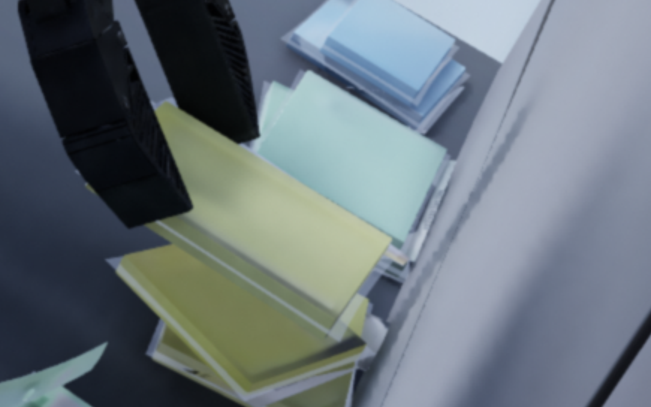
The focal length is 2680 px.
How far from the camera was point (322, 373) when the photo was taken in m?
1.04

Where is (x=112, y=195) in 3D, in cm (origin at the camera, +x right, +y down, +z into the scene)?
(-7.5, -0.3, 94.8)

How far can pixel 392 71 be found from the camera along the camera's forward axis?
1.28m

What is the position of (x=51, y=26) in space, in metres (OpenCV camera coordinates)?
(-0.095, -0.061, 0.925)

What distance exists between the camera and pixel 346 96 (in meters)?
1.24

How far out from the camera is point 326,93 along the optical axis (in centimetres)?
122.8

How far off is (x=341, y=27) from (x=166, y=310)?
1.034 ft

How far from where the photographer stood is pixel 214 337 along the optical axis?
1005 millimetres

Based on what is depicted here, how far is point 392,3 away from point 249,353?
1.229ft

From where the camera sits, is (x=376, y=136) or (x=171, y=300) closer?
(x=171, y=300)

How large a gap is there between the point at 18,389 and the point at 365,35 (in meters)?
0.44

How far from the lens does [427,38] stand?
1.33 m

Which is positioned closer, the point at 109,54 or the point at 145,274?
the point at 109,54

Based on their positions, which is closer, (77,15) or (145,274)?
(77,15)

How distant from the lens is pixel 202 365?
1005 mm

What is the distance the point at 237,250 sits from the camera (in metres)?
0.96
